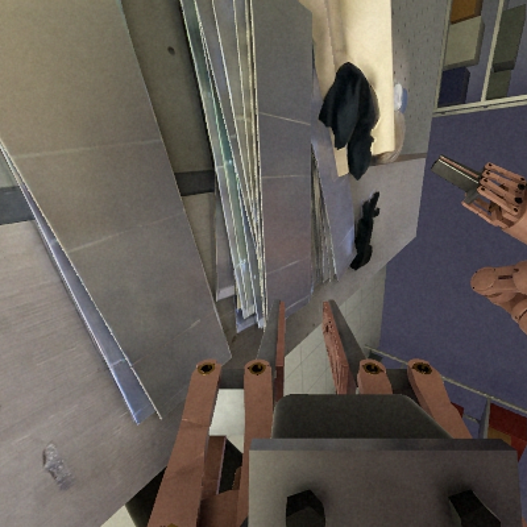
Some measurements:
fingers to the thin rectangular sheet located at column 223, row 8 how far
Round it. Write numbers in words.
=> twenty-seven centimetres
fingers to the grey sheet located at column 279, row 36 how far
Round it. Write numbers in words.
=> twenty-nine centimetres
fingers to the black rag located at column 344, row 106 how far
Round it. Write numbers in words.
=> thirty-six centimetres
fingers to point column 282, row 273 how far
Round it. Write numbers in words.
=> nineteen centimetres
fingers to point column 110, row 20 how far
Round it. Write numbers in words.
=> twenty-four centimetres
